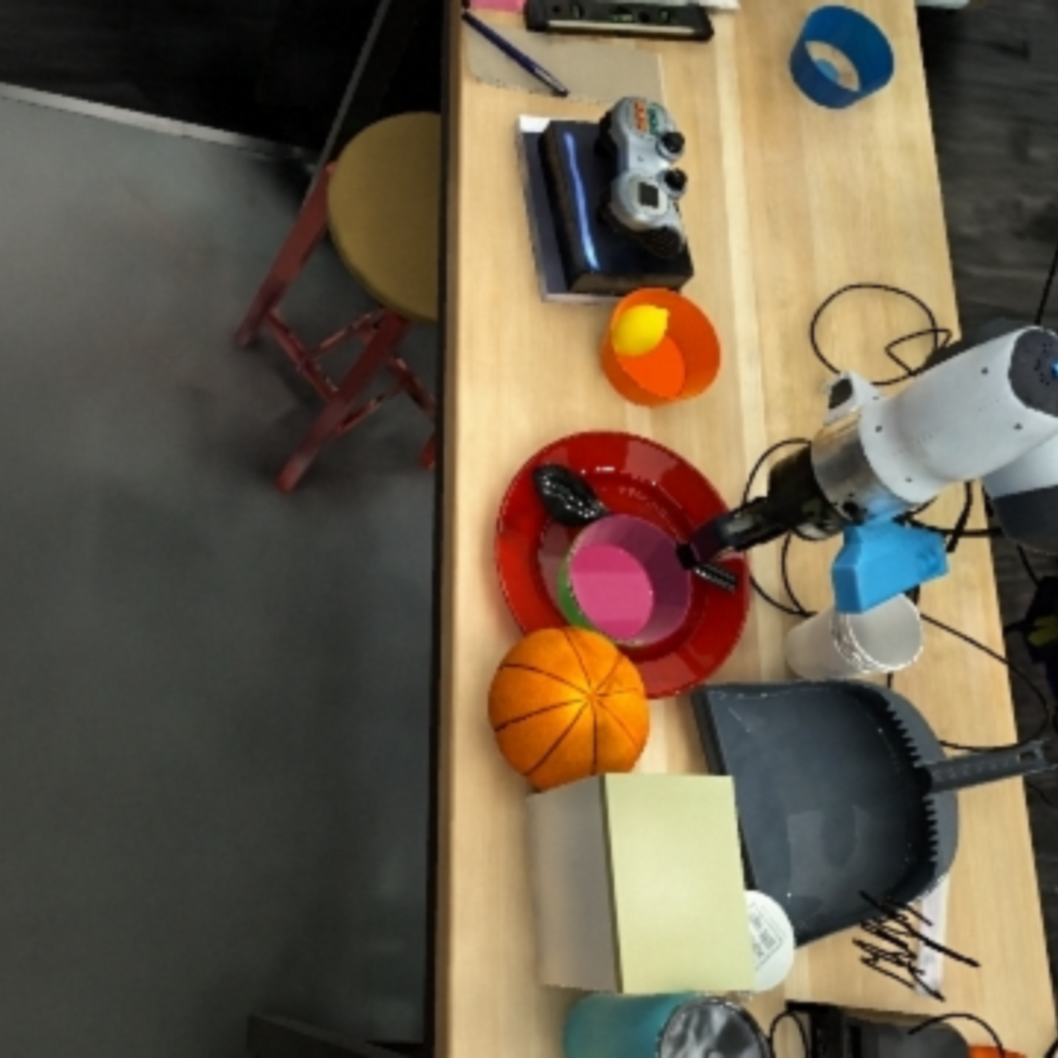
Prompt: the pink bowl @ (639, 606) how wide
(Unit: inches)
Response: 4

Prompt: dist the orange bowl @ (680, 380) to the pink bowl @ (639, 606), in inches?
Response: 10

